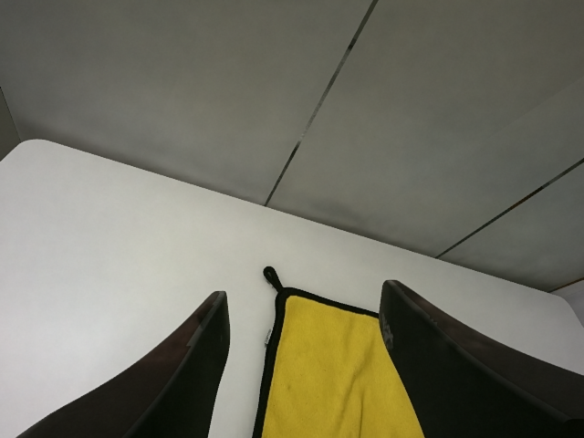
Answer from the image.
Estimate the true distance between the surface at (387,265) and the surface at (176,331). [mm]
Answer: 519 millimeters
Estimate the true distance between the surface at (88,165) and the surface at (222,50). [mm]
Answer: 262 millimeters
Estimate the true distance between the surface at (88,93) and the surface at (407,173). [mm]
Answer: 481 millimeters
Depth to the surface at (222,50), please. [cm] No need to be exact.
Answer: 34 centimeters
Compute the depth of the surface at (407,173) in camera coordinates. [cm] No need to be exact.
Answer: 47 centimeters
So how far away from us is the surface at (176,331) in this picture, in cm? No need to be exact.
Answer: 8 centimeters
